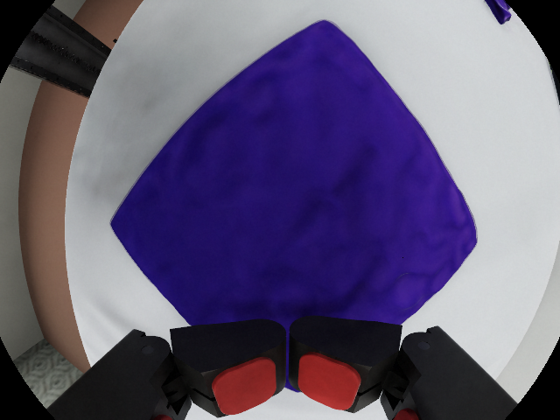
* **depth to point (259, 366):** 0.071 m
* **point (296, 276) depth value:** 0.140 m
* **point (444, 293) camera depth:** 0.147 m
